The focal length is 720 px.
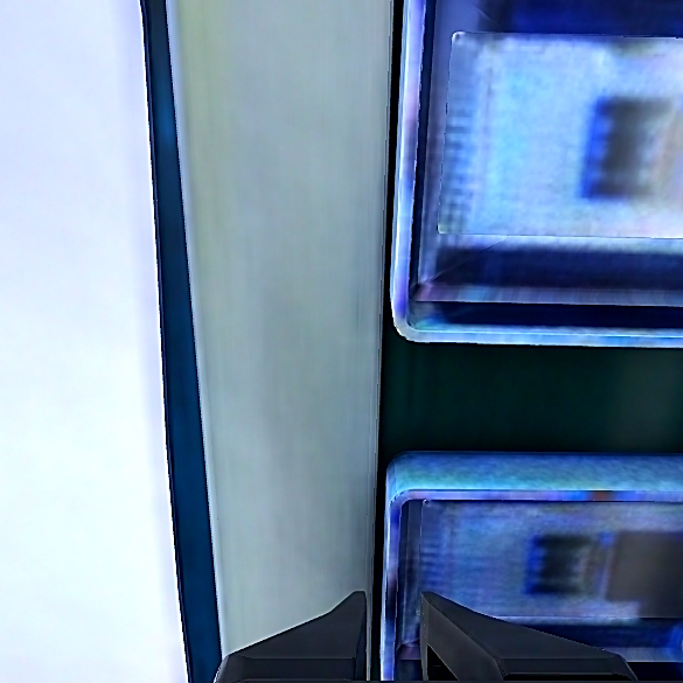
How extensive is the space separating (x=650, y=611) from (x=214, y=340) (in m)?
0.139

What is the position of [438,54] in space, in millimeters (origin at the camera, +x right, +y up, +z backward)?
(19, 55, -139)

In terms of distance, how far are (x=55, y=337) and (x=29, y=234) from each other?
2.4cm

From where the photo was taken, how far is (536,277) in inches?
6.17

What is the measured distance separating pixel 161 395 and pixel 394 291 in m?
0.061

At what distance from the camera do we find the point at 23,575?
188 millimetres

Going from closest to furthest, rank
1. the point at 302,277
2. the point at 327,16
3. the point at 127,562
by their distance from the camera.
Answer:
the point at 327,16
the point at 302,277
the point at 127,562

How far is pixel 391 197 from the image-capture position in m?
0.153

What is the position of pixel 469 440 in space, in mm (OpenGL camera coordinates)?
(32, -24, -177)

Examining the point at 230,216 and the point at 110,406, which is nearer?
the point at 230,216

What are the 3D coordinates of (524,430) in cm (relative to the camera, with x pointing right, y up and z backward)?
(4.5, -2.2, -17.6)

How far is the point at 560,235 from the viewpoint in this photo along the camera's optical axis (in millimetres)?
152

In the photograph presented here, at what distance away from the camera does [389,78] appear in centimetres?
13.4

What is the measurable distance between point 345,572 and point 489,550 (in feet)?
0.125

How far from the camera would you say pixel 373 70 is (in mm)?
133

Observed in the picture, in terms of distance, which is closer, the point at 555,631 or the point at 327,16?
the point at 327,16

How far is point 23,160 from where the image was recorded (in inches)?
5.67

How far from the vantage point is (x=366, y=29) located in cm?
13.1

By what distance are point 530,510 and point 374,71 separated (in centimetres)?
11.2

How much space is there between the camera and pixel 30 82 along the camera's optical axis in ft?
0.453

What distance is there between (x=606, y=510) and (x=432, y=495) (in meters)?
0.052

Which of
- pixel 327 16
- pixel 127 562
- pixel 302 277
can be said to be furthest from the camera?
pixel 127 562
